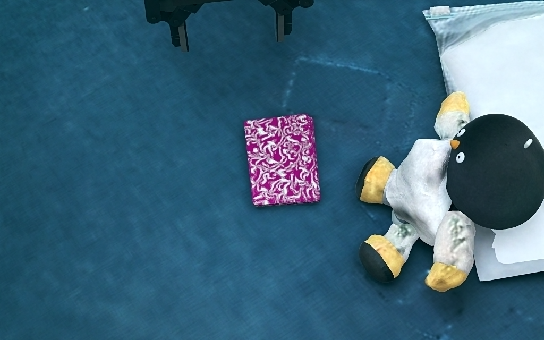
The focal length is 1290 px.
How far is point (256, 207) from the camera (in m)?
1.094
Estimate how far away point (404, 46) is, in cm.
118.1
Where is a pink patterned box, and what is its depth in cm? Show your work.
Location: (269, 144)
Edges: (248, 163), (313, 156)
Span in the image = √((313 − 248)² + (163 − 156)²) = 65 px
Real span ≈ 5.7 cm
Distance = focal length × real span ÷ span in the image = 1290 × 5.7 ÷ 65 = 113.1 cm
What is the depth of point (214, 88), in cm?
116.1
